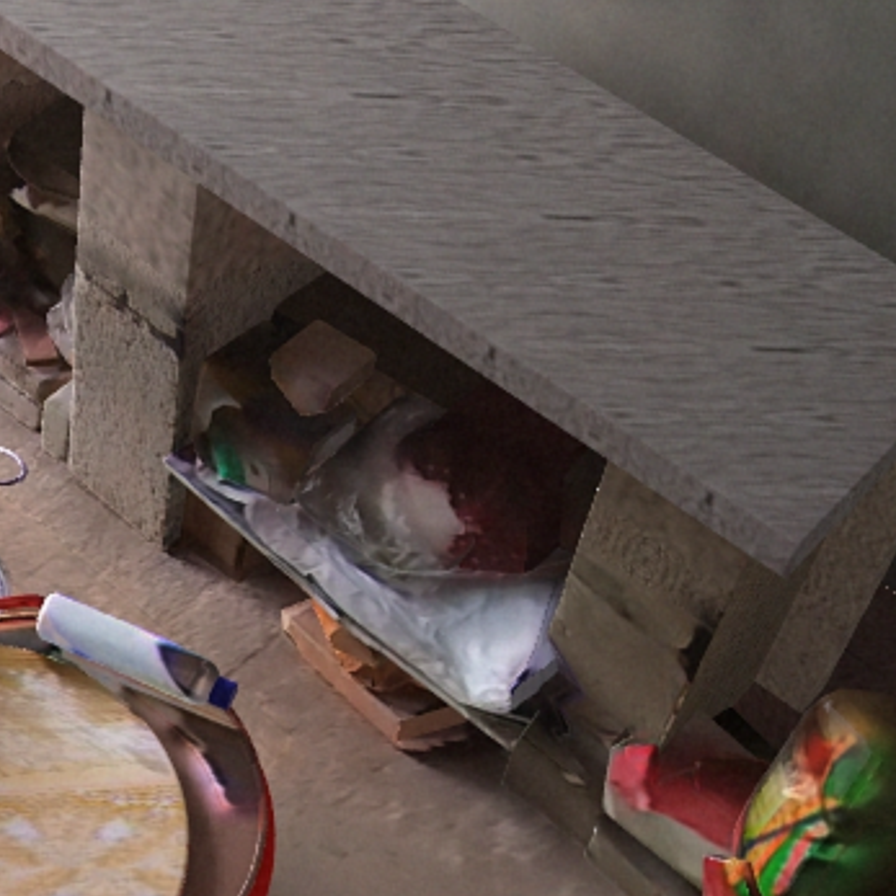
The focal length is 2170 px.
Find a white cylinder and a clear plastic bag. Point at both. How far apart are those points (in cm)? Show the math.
White cylinder: pixel (109, 651), depth ≈ 222.3 cm
Clear plastic bag: pixel (375, 484), depth ≈ 272.3 cm
Offset across the image ≈ 35.6 cm
Depth offset = 272.3 - 222.3 = 50.0 cm
Straight-line distance = √(offset across the image² + depth offset²) = √(35.6² + 50.0²) = 61.4 cm
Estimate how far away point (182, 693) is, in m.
2.212
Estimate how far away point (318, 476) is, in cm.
277.1
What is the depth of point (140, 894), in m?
2.077
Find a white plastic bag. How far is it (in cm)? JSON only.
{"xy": [486, 654], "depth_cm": 265.9}
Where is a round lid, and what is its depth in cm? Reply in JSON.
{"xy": [71, 809], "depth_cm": 212.8}
